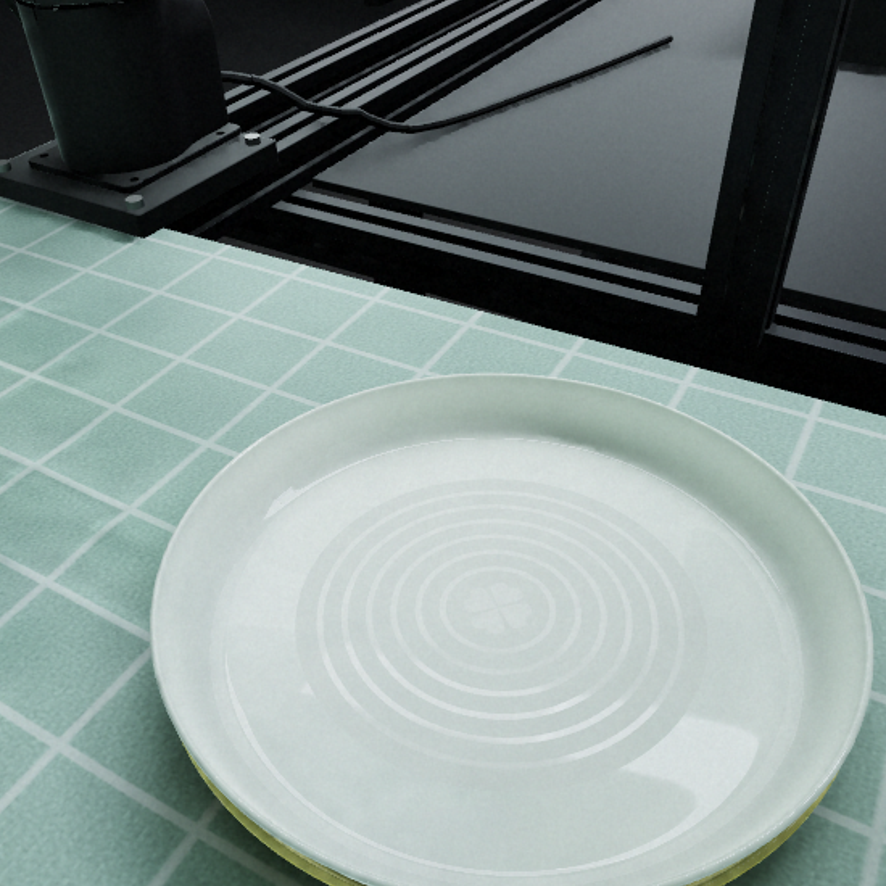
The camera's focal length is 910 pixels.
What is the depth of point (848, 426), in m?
0.328
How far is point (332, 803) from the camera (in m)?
0.210
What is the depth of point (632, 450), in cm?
30.4
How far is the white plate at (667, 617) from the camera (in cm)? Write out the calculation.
True span ≈ 18.0 cm
Opposite edges: (149, 644), (873, 644)
Apparent span = 873 - 149 = 724 px
Distance from the camera = focal length * true span / apparent span = 910 * 18.0 / 724 = 22.6 cm
